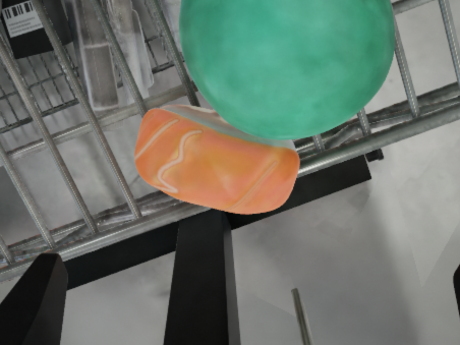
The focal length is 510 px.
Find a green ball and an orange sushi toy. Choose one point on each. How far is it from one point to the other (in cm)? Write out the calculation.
Green ball: at (254, 69), depth ≈ 13.6 cm
Orange sushi toy: at (179, 146), depth ≈ 17.5 cm
Difference in the image plane ≈ 3.1 cm
Depth difference = 17.5 - 13.6 = 3.9 cm
Straight-line distance = sqrt(difference in the image plane^2 + depth difference^2) = sqrt(3.1^2 + 3.9^2) = 5.0 cm
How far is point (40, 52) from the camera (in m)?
0.66
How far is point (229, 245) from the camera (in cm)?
81.1
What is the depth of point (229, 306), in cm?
62.8
